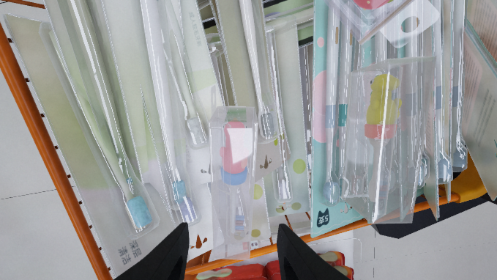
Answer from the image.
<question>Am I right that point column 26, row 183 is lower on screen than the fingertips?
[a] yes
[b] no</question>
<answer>b</answer>
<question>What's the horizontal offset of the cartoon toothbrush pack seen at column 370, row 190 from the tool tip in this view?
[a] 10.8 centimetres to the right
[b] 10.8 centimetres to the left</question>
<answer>a</answer>
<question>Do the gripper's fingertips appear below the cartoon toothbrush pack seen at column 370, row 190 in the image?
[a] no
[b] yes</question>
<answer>b</answer>
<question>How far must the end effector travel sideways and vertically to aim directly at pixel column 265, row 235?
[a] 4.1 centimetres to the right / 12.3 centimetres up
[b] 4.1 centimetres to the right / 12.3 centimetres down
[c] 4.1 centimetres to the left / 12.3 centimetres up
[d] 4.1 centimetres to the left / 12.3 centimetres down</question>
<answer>b</answer>
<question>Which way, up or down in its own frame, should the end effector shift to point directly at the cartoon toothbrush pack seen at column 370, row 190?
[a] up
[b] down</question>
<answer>b</answer>
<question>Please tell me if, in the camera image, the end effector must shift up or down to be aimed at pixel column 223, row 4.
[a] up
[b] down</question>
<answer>a</answer>
